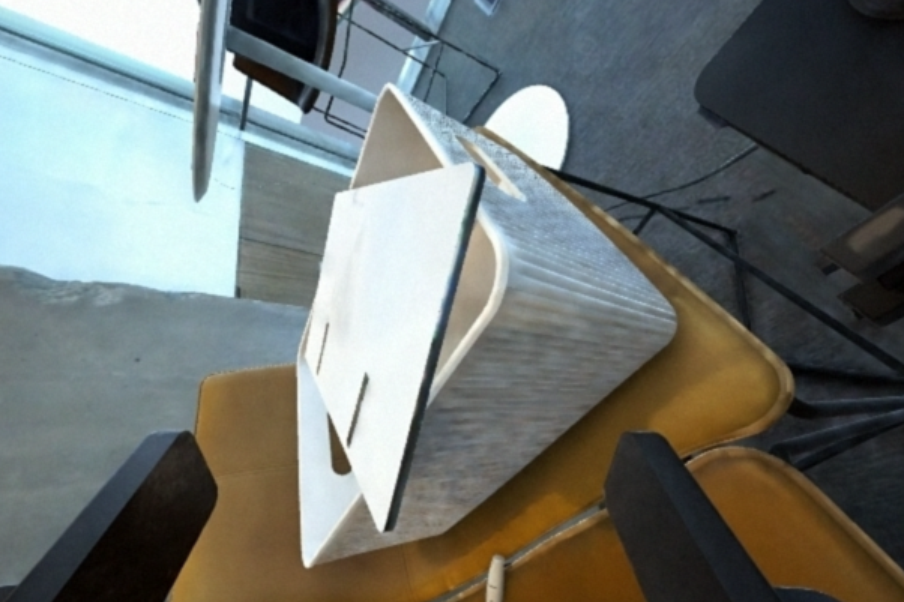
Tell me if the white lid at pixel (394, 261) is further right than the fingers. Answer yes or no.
No.
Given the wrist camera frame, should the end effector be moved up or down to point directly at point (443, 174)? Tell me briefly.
Move up in the image.
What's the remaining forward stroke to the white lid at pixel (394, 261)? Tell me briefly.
Looks like 15.9 centimeters.
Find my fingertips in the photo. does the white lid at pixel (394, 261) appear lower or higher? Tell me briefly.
In the photo, the white lid at pixel (394, 261) appears higher than the fingertips.
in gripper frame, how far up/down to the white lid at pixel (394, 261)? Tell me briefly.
It's 1.9 centimeters down.
